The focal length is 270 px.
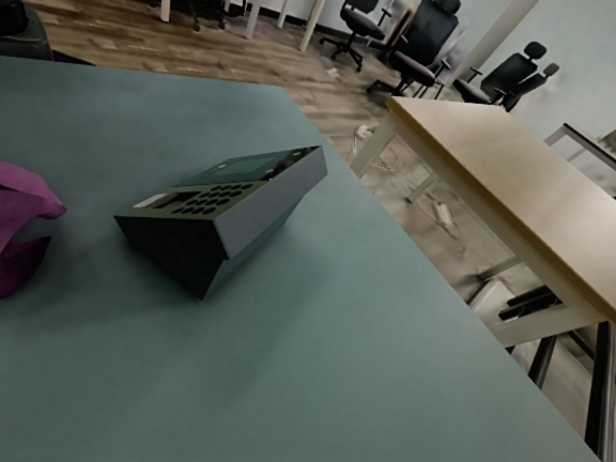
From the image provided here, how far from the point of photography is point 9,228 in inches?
6.16

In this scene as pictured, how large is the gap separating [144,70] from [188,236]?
6.604 ft

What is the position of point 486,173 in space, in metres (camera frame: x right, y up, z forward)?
(0.495, 0.164, 0.827)

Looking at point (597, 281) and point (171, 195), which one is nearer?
point (171, 195)

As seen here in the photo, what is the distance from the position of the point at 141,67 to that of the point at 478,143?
6.216ft

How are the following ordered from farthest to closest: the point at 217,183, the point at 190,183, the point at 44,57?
the point at 44,57
the point at 190,183
the point at 217,183

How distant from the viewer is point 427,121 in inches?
34.60

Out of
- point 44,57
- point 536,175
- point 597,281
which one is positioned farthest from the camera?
point 536,175

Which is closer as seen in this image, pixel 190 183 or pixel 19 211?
pixel 19 211

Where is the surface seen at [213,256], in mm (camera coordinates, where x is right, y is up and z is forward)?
(-65, -16, 175)

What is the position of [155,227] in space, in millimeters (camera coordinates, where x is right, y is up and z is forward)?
(-115, 3, 192)

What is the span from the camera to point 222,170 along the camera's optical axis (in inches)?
10.65

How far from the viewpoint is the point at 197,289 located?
22.5cm

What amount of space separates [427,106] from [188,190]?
3.245 feet

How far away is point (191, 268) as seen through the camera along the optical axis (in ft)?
0.69

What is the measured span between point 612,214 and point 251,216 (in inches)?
65.65

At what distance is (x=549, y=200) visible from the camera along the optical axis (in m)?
0.95

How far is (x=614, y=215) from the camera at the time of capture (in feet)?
4.11

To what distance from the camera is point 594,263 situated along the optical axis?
2.555 ft

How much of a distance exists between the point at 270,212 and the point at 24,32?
18.22 inches

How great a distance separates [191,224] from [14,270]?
0.431 ft

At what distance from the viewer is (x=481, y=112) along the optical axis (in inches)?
52.64
